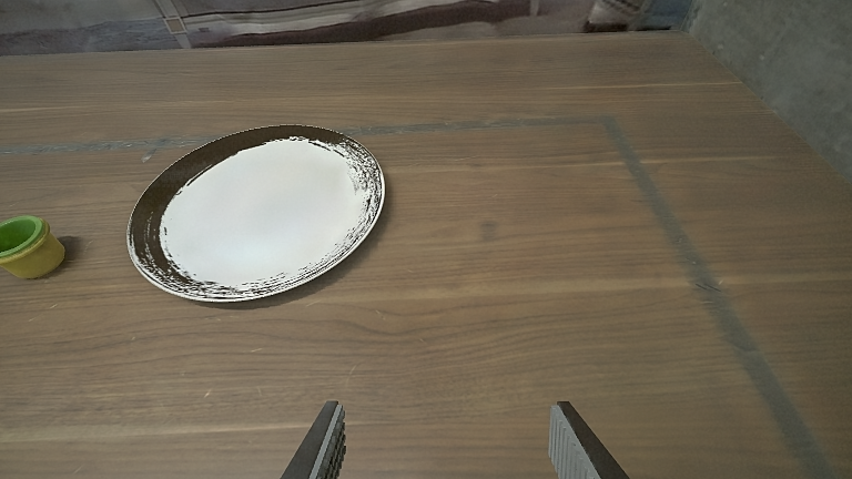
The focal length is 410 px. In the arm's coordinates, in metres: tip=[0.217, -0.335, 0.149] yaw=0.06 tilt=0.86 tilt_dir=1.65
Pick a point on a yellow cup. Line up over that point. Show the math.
Yellow cup: pixel (34, 261)
Spot straight below the gripper: (442, 475)
Offset right in the picture ≈ -0.373 m
Offset up in the picture ≈ 0.172 m
Picture right, in the arm's axes = (cos(yaw), sin(yaw)) = (cos(0.06), sin(0.06)) = (0.998, 0.060)
Picture up, in the arm's axes = (-sin(yaw), cos(yaw)) = (-0.060, 0.998)
Move = offset right × picture right + offset up × picture up = -0.373 × (0.998, 0.060) + 0.172 × (-0.060, 0.998) = (-0.383, 0.149) m
Goal = tip + move = (0.217, -0.335) + (-0.383, 0.149) = (-0.166, -0.186) m
Distance to move = √((-0.383)² + 0.149²) = 0.411 m
Lined up to begin with (within 0.02 m)? 0.411 ≥ 0.02, so no
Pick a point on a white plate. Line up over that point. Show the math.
White plate: pixel (220, 205)
Spot straight below the gripper: (442, 475)
Offset right in the picture ≈ -0.237 m
Offset up in the picture ≈ 0.260 m
Picture right, in the arm's axes = (cos(yaw), sin(yaw)) = (cos(0.06), sin(0.06)) = (0.998, 0.060)
Picture up, in the arm's axes = (-sin(yaw), cos(yaw)) = (-0.060, 0.998)
Move = offset right × picture right + offset up × picture up = -0.237 × (0.998, 0.060) + 0.260 × (-0.060, 0.998) = (-0.252, 0.245) m
Goal = tip + move = (0.217, -0.335) + (-0.252, 0.245) = (-0.035, -0.090) m
Distance to move = √((-0.252)² + 0.245²) = 0.351 m
Lined up to begin with (within 0.02 m)? 0.351 ≥ 0.02, so no
